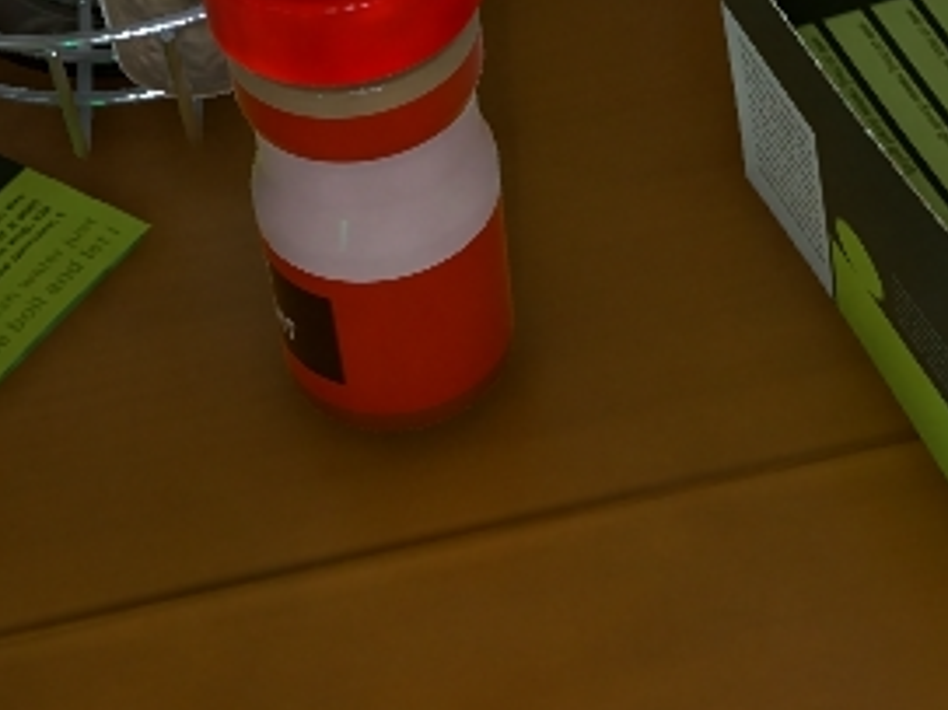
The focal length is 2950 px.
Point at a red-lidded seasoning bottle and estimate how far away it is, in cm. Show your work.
Position in the image: (344, 274)
Opposite edges: (263, 252), (503, 208)
Span in pixels = √((503 − 263)² + (252 − 208)²) = 244 px
Real span ≈ 5.0 cm
Distance = focal length × real span ÷ span in pixels = 2950 × 5.0 ÷ 244 = 60.5 cm
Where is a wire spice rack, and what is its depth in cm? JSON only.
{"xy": [19, 22], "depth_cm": 72.8}
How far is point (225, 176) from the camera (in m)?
0.69
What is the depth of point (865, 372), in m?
0.63
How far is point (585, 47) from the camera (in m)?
0.71
